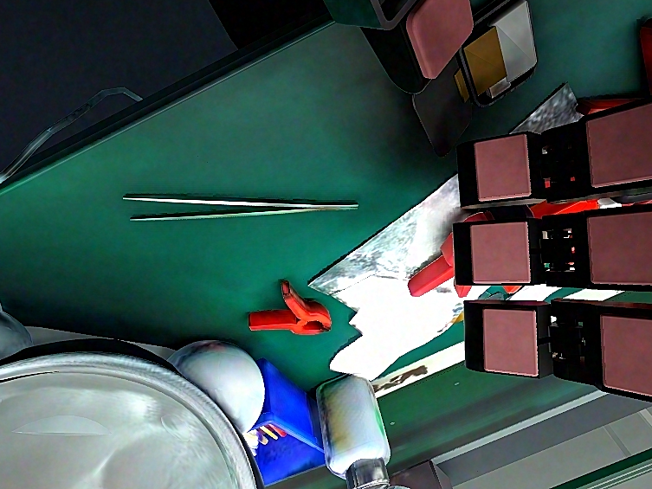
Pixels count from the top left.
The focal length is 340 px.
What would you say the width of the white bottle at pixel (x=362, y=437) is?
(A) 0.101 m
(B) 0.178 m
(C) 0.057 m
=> (C)
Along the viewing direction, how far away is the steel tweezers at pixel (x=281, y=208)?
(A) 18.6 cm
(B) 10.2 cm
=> (A)
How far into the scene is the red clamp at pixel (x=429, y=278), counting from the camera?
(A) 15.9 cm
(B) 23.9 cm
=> (B)
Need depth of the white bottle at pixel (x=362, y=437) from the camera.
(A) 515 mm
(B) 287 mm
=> (B)
